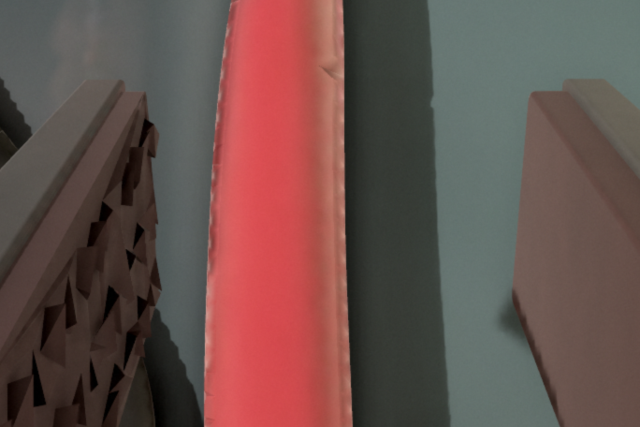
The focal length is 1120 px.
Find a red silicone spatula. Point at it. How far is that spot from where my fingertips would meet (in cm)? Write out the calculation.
Where the fingertips would meet: at (340, 197), depth ~ 9.7 cm
Red silicone spatula: at (291, 49), depth ~ 14.6 cm
Forward = object depth - fingertip depth = 14.6 - 9.7 = 4.9 cm
Right of the fingertips ~ -0.3 cm
Down from the fingertips ~ -2.3 cm
Straight-line distance = sqrt(forward**2 + right**2 + down**2) = sqrt(4.9**2 + (-0.3)**2 + (-2.3)**2) = 5.4 cm
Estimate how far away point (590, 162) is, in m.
0.074
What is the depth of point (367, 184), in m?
0.162
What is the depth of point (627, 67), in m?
0.165
